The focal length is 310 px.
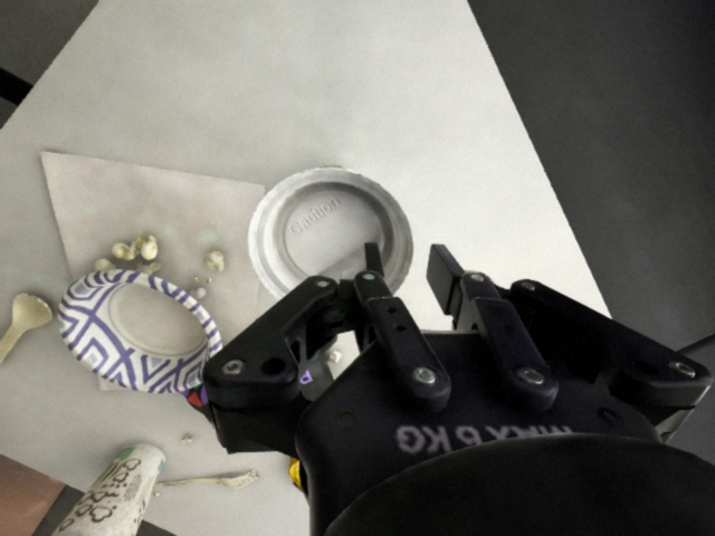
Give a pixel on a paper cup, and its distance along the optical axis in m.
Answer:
(117,487), 0.376 m

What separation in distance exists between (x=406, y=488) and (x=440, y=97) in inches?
10.76

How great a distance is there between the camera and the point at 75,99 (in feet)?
0.798

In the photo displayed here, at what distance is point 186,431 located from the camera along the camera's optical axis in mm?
424

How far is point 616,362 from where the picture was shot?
0.087m

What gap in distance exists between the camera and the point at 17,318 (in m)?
0.324

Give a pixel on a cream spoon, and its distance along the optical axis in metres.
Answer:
[25, 318], 0.326 metres

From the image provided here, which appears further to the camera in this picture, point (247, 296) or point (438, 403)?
point (247, 296)

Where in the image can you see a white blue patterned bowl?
[115,332]

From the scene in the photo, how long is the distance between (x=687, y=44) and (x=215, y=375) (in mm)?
736

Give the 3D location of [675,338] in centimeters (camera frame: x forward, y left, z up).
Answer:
(71.1, -72.8, -16.2)

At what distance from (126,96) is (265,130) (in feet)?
0.352

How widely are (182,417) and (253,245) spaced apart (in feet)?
1.177

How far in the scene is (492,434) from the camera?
0.067 m

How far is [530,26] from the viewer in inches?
17.37

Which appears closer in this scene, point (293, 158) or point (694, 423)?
point (293, 158)

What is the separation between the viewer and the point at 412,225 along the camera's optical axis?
29.8 centimetres

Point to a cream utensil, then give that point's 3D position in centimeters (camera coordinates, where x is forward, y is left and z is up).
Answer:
(232, 481), at (45.6, 18.3, -31.5)

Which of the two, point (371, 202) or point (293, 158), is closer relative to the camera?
point (371, 202)

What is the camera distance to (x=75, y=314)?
0.971ft

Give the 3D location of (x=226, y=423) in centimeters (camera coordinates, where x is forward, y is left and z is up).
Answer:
(7.9, 3.3, -3.9)
